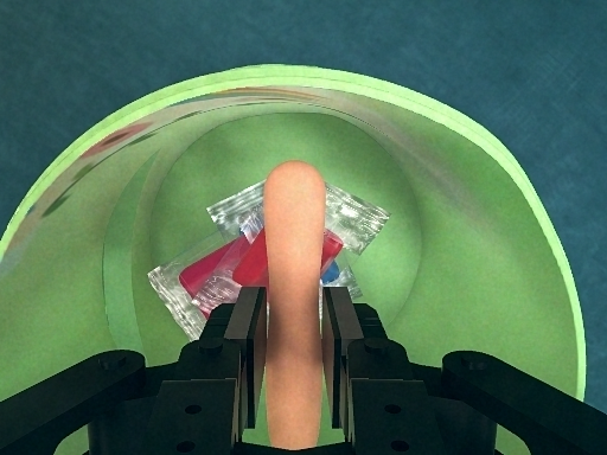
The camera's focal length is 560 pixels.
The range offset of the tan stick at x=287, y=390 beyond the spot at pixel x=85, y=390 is 5.6 cm.
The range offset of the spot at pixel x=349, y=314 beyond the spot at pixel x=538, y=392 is 3.6 cm.
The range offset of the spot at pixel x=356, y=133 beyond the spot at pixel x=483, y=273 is 5.5 cm.
